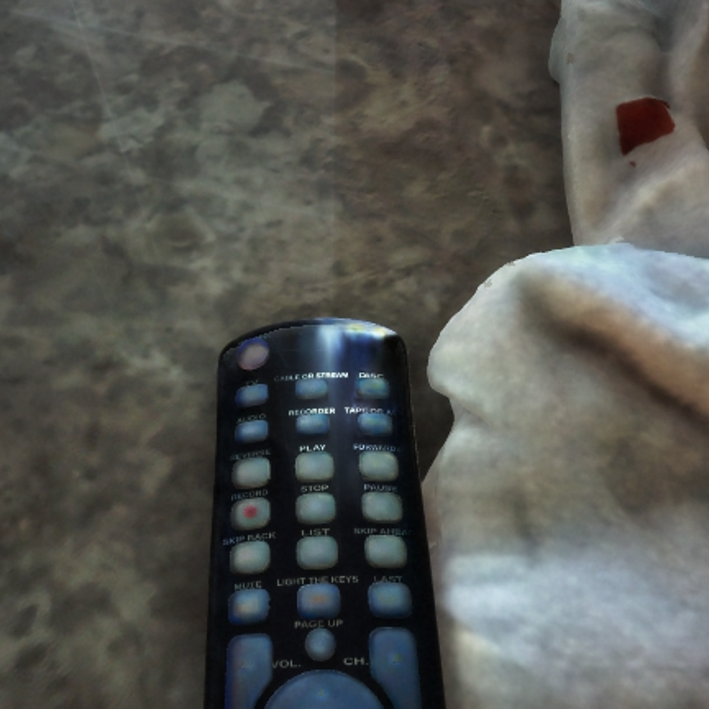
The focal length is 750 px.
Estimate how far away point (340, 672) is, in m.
0.144
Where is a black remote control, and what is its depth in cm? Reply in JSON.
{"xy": [286, 417], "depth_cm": 17.5}
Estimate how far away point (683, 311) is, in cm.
16.9
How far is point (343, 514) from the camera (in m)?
0.161
